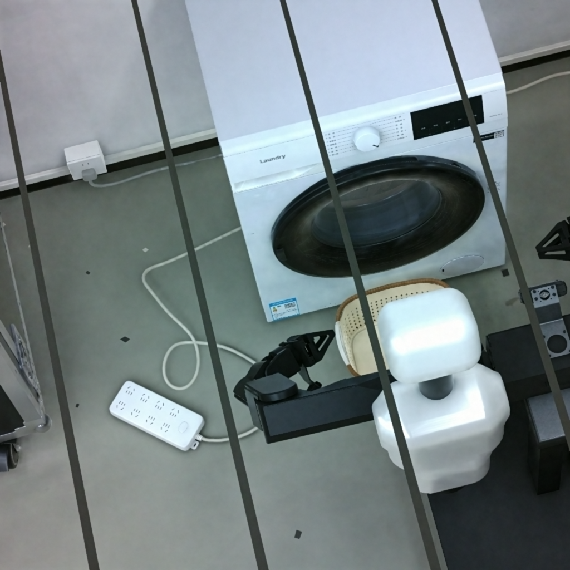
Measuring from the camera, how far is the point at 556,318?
374.7 centimetres

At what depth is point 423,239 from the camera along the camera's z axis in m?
4.293

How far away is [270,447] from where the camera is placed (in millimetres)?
4470

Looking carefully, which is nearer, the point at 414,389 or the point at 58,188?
the point at 414,389

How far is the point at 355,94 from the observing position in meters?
3.862

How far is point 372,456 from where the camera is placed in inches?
174.59

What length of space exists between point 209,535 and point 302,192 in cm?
89.4

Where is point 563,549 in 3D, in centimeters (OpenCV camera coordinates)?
(59.9, 56.9, 404.5)

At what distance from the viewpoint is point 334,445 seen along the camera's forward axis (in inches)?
175.45

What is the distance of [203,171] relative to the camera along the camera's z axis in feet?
15.745

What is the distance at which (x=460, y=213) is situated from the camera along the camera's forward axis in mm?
4204

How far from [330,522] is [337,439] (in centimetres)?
20.6

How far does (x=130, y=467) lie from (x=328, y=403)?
2.864 feet

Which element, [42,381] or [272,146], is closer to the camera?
[272,146]

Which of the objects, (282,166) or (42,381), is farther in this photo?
(42,381)

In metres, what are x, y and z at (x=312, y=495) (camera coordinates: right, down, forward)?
(0.065, 0.495, 4.410)

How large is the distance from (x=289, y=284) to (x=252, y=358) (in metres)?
0.265

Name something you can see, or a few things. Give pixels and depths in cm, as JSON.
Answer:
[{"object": "power strip cable", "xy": [167, 353], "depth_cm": 457.0}, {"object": "white power strip", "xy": [167, 428], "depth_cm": 448.4}]
